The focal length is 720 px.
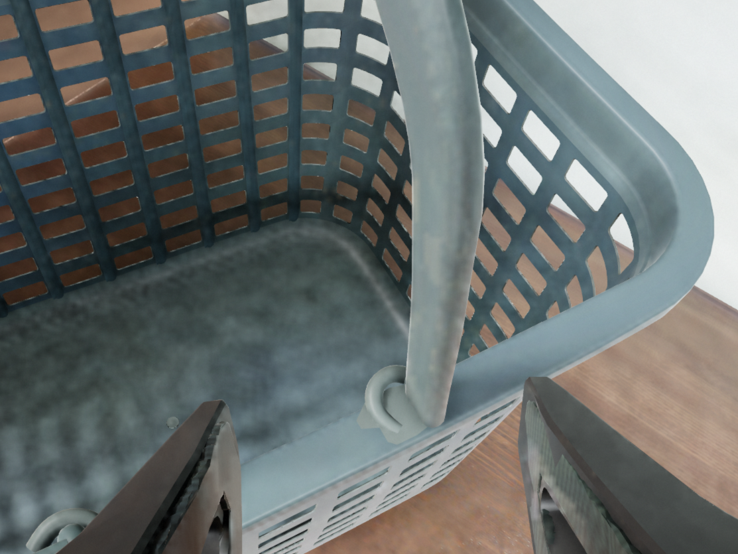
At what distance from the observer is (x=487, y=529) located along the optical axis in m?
0.47

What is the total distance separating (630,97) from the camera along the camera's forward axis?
0.31 metres

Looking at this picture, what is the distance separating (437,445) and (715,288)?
376 mm

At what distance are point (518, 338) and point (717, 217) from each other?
0.39 meters

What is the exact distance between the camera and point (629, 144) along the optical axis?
0.993 feet

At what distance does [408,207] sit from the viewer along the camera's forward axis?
1.564 feet

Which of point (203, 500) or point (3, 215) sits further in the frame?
point (3, 215)

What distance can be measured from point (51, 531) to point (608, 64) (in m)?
0.48

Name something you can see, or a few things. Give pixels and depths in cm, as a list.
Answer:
- grey plastic basket [306,366]: 49.5 cm

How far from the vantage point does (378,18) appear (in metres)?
0.63

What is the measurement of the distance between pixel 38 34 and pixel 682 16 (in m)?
0.39

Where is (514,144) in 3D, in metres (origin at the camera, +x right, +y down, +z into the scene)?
(0.073, -0.066, 0.364)

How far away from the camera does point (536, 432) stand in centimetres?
9.1

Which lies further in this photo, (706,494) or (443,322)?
(706,494)

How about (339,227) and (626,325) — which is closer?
(626,325)

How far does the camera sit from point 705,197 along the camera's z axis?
280 millimetres

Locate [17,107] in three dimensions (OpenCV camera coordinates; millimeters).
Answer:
(-295, -142, 614)

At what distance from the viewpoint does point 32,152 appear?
16.05 inches
